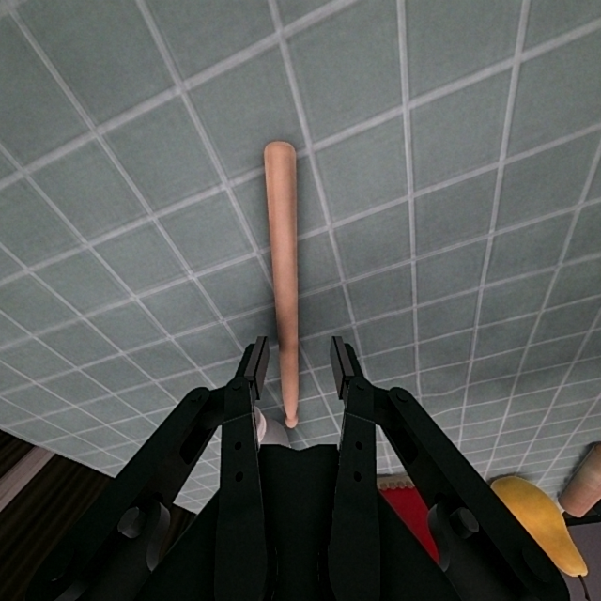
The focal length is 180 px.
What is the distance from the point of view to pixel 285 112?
0.09 meters

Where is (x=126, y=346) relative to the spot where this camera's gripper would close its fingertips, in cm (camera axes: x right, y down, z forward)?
(-14.6, 0.3, 1.6)

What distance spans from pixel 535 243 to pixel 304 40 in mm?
175

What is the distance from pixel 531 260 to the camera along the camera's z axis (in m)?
0.12

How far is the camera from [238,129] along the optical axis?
0.09 m

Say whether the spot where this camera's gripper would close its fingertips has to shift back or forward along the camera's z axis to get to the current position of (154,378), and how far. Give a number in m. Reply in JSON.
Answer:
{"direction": "forward", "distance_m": 0.036}

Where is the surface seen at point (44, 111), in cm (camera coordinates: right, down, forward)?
(-12.0, -8.9, 8.4)

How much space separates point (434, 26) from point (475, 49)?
0.02m

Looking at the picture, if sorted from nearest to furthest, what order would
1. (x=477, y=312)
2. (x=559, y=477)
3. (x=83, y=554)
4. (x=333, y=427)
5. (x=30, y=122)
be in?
(x=83, y=554) → (x=30, y=122) → (x=477, y=312) → (x=333, y=427) → (x=559, y=477)

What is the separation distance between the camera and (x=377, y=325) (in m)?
0.15

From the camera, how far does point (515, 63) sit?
8.1 cm

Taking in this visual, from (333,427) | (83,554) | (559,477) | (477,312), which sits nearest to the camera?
(83,554)

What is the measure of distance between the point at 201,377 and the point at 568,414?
0.43 m

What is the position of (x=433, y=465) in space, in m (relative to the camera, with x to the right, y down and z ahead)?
(0.050, 0.061, 0.067)

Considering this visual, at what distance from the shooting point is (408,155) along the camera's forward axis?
95 mm

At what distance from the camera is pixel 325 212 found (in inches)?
4.19

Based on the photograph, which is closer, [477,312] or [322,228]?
[322,228]

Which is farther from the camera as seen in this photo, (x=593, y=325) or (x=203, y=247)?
(x=593, y=325)

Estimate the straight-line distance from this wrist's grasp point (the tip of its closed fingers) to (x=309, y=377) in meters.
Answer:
0.06

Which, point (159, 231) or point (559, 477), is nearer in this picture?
point (159, 231)

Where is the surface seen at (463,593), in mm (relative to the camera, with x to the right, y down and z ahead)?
(43, 78, 47)

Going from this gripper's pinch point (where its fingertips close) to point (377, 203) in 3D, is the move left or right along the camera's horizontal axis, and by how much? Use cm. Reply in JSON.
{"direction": "right", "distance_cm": 4.6}

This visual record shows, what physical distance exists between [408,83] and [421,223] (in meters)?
0.06

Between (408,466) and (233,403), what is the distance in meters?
0.08

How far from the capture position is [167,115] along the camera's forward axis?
8.6 centimetres

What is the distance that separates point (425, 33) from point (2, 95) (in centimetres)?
18.9

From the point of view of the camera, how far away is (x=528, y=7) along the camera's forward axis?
7.3 cm
